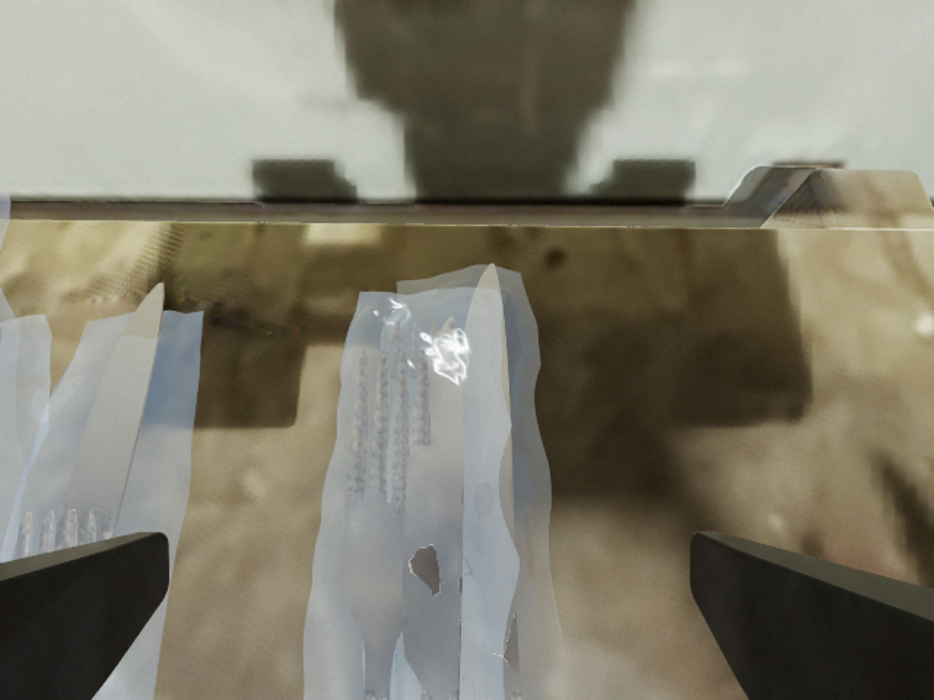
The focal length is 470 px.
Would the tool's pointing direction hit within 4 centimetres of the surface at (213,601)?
no
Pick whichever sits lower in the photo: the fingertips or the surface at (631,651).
the surface at (631,651)
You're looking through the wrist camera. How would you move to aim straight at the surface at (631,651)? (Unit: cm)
4.5 right, then 3.5 down
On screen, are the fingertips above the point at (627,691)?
yes
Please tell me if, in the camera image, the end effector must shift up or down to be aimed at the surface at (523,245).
up
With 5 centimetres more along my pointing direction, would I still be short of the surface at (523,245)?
yes
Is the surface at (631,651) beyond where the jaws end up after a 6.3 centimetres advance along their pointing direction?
no
